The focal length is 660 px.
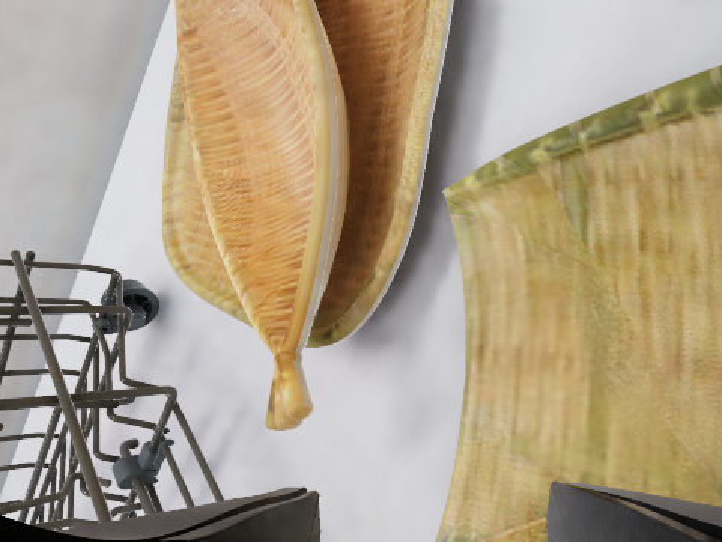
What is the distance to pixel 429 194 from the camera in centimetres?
26.2

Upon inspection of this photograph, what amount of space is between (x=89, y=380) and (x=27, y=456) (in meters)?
0.173

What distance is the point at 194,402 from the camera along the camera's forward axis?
39.9 cm

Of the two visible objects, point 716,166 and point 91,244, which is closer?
point 716,166

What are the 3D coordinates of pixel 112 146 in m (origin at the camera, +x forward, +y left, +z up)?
(0.554, 0.204, 0.102)

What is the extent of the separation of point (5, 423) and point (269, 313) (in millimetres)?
565

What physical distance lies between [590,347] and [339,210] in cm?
10.3

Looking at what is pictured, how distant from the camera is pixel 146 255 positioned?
1.526 feet

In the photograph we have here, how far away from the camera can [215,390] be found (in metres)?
0.381

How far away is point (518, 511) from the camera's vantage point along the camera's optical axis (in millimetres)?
196

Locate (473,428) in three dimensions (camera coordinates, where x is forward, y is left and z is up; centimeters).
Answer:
(20.7, -3.6, -5.0)

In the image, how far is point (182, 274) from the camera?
1.159 feet

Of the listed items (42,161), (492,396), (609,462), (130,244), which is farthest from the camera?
(42,161)

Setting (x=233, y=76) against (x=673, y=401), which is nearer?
(x=673, y=401)

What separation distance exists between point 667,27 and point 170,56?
352mm

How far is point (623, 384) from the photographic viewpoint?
182 mm

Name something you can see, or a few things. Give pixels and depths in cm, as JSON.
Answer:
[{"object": "orange leaf shaped plate", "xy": [286, 66], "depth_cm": 31.3}, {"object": "wire dish rack", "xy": [136, 313], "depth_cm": 41.6}]

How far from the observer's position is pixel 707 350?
16.8cm
